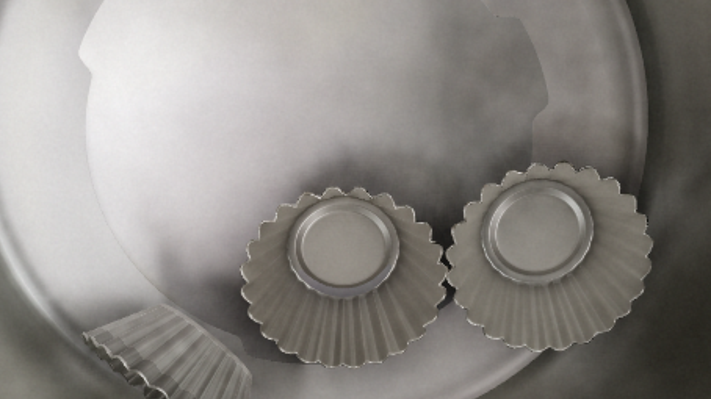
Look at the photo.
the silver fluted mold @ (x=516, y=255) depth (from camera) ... 0.292m
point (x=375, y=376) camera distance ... 0.308m
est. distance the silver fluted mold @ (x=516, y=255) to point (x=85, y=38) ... 0.129m
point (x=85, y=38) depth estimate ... 0.274m
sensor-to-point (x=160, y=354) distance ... 0.265m
